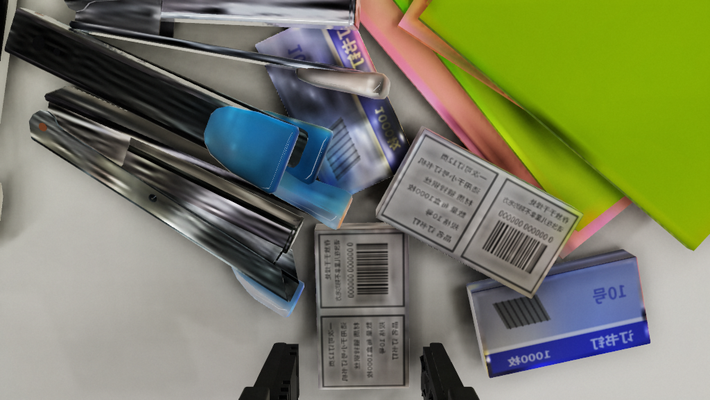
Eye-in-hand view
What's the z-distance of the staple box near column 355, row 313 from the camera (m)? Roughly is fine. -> That's 0.19 metres.
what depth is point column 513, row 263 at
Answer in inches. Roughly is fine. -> Close to 7 inches.
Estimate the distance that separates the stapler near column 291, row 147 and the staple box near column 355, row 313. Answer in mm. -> Around 67 millimetres, point to point.
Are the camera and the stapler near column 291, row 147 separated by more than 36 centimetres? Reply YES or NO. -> NO
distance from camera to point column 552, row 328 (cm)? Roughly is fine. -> Roughly 20 centimetres from the viewpoint.
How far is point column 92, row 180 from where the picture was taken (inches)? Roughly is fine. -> That's 8 inches.
